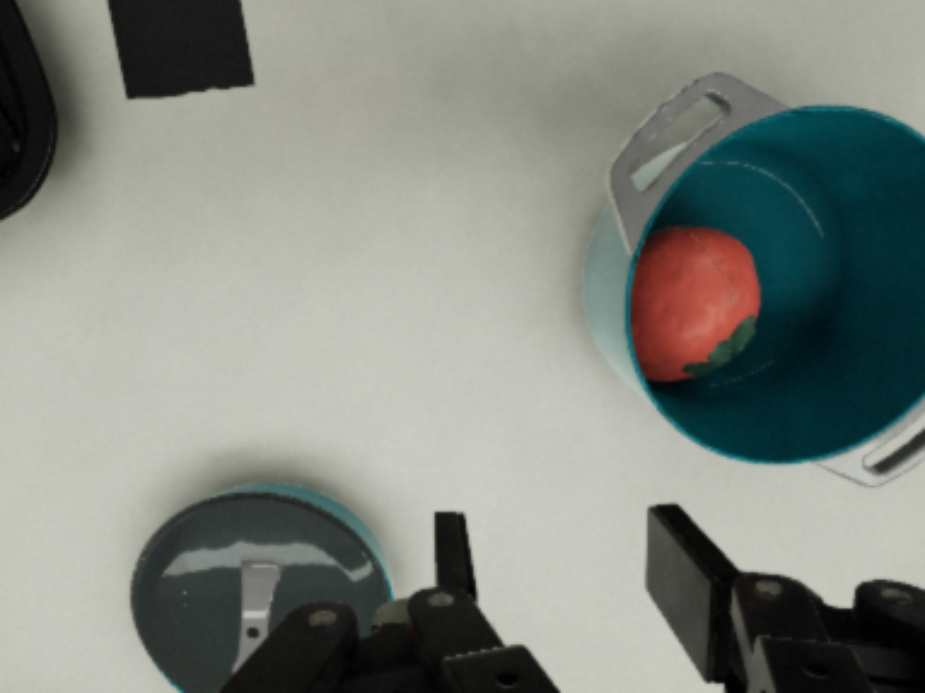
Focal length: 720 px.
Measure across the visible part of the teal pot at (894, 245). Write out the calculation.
True size ≈ 11.6 cm
Edges: (746, 463), (835, 106)
Size in pixels = √((835 − 746)² + (463 − 106)²) = 368 px
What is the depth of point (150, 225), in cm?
29.6
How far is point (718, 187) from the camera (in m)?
0.29
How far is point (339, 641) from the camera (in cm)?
11.0
